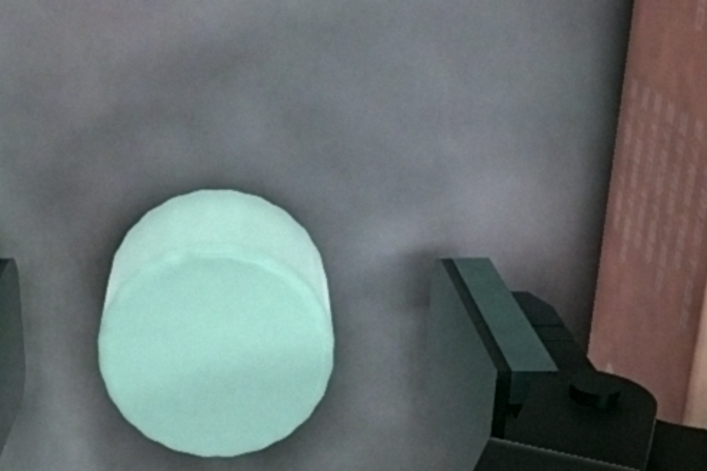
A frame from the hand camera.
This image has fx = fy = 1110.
Operator: Planning a pinch grasp: is the toothpaste tube cap seen at [230, 309] narrower than the 1 centimetre finger gap? Return a boolean.
Robot: false
Operator: Please report the distance between the lens and the toothpaste tube cap seen at [230, 309]. Measure in centimeters.
Robot: Roughly 14.3 centimetres from the viewpoint.
